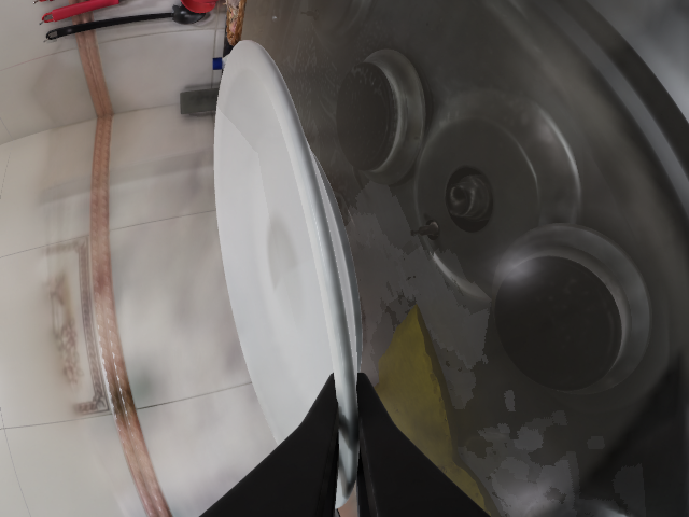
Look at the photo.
Could you tell me how far apart the white plate at pixel (313, 321) and the grey slab at pixel (198, 98) really are?
A: 28.2 inches
B: 55.7 inches
A: 28.2 inches
what is distance between the black hanging utensil at pixel (183, 16) and the red ladle at pixel (94, 5)
A: 7.1 inches
B: 3.4 inches
C: 0.8 inches
D: 1.7 inches
A: 7.1 inches
Where along the depth axis is the black hanging utensil at pixel (183, 16), counting from the camera?
A: 9.6 inches
B: 18.7 inches
C: 4.9 inches
B: 18.7 inches
Taking 7.7 inches as the threshold, is the white plate at pixel (313, 321) beyond it from the camera?
A: Yes
B: No
B: No
Give me the depth of the surface at (173, 491).
A: 32.8 inches
B: 16.0 inches
C: 46.9 inches
D: 22.9 inches
B: 16.0 inches
The grey slab at pixel (198, 98) is how far from the camera?
A: 41.7 inches
B: 16.1 inches
C: 25.9 inches
D: 10.0 inches
C: 25.9 inches
Could you estimate how far the surface at (120, 348) is from the camera?
A: 11.2 inches
B: 18.4 inches
B: 18.4 inches
Let me know the depth of the red ladle at pixel (94, 5).
A: 32.8 inches
B: 13.9 inches
C: 21.3 inches
B: 13.9 inches
